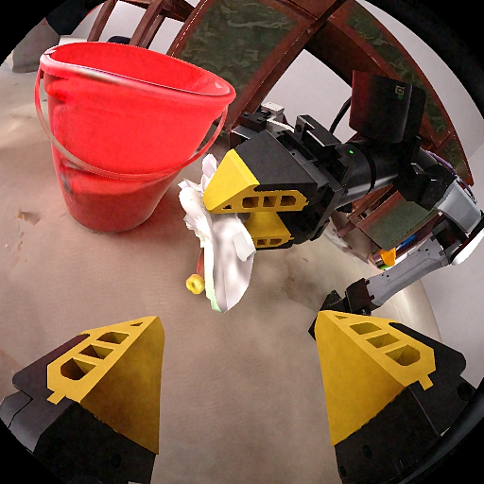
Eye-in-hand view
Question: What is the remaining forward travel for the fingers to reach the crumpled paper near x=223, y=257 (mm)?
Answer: 47 millimetres

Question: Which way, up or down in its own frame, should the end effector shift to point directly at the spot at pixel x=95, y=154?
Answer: up

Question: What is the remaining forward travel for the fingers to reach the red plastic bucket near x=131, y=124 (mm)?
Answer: 147 millimetres

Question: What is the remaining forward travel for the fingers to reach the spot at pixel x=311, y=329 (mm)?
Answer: 259 millimetres

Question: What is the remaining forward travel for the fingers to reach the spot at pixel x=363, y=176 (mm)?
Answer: 87 millimetres

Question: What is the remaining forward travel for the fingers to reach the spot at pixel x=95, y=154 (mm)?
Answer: 149 millimetres

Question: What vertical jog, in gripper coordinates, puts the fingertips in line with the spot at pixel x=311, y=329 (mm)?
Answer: 307 millimetres down

